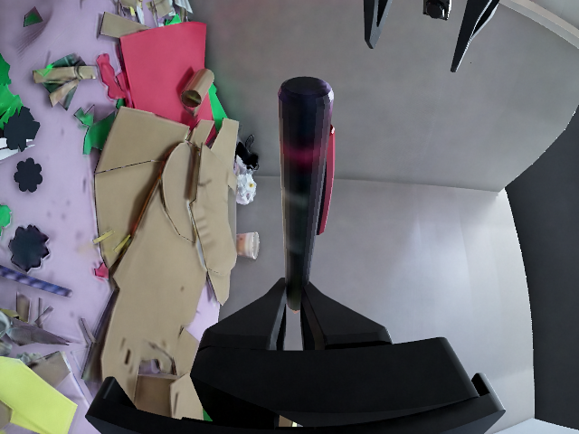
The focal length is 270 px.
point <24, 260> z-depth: 0.136 metres
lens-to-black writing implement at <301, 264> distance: 0.098 metres
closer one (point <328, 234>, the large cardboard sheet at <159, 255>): the large cardboard sheet at <159, 255>
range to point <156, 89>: 0.301 metres
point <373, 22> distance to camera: 0.123 metres
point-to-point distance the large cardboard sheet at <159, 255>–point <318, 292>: 0.298 metres
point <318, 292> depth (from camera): 0.108 metres
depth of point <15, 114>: 0.113 metres
